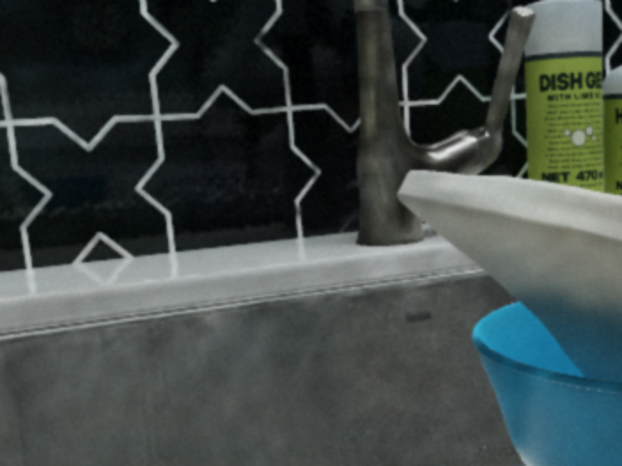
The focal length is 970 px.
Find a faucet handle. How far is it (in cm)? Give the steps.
Location: (493, 139)
Edges: (481, 148), (518, 7)
Span in the image = √((518 - 481)² + (148 - 7)²) = 146 px
Real span ≈ 10.7 cm
Depth = focal length × real span / span in the image = 970 × 10.7 / 146 = 71.1 cm
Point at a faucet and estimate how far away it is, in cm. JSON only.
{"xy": [390, 142], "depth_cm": 72.3}
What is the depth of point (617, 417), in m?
0.193
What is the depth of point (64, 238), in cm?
73.3
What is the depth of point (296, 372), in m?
0.679
